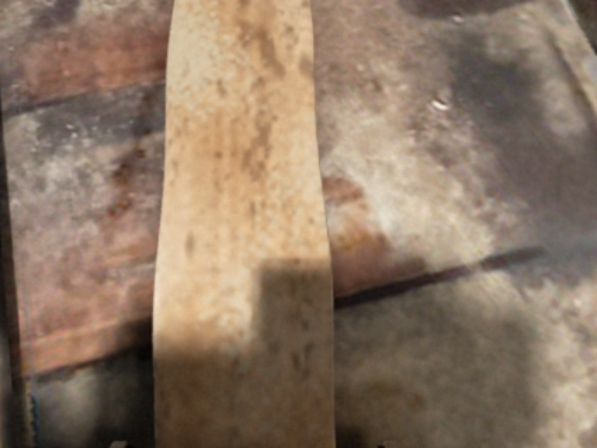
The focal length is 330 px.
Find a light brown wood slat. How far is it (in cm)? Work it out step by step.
Location: (221, 323)
Opposite edges: (160, 217), (327, 217)
Apparent size = 327 - 160 = 167 px
Real size ≈ 6.4 cm
Distance from the camera = focal length * real size / apparent size = 330 * 6.4 / 167 = 12.6 cm
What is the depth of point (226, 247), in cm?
12.2
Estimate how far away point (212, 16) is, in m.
0.144
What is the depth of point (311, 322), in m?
0.118
